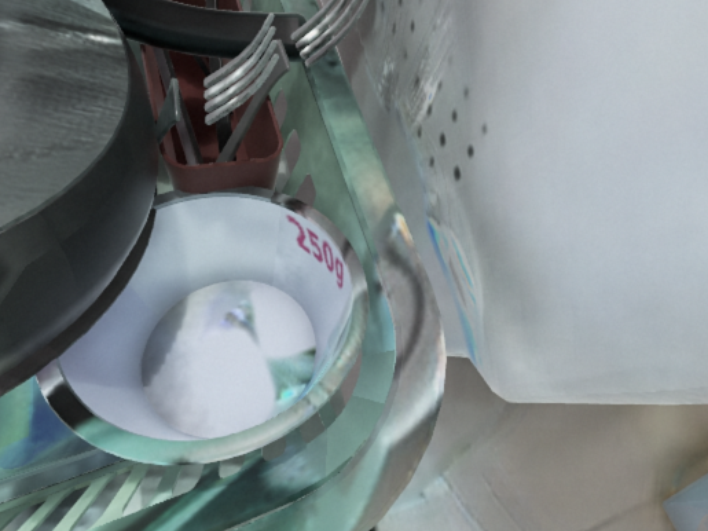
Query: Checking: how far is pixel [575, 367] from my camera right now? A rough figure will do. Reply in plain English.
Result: I'd say 0.12 metres.
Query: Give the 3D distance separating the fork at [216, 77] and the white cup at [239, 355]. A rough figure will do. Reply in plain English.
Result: roughly 0.13 metres
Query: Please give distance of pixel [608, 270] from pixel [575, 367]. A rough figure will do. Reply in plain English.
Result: Somewhere around 0.04 metres.
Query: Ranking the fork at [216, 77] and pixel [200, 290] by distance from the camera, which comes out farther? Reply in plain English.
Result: It would be pixel [200, 290].
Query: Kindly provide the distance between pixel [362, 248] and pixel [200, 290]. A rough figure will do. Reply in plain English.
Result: 0.10 metres or so.
